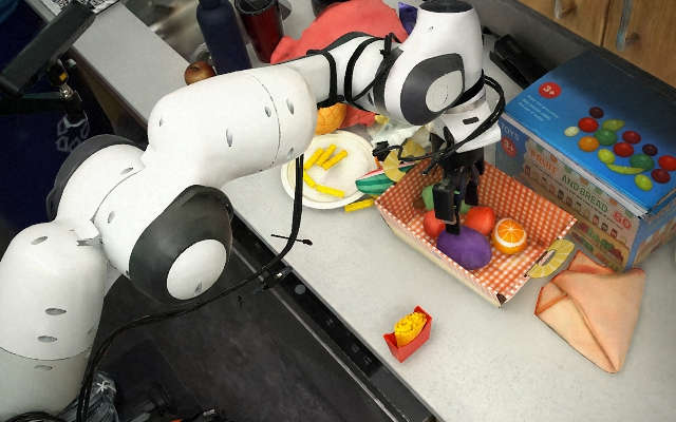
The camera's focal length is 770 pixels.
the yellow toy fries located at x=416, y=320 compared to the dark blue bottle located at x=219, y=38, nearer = the yellow toy fries
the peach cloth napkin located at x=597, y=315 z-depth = 1.1 meters
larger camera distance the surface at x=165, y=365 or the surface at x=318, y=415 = the surface at x=318, y=415
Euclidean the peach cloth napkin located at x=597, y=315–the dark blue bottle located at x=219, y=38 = 0.8 meters
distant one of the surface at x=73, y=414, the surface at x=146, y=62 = the surface at x=146, y=62
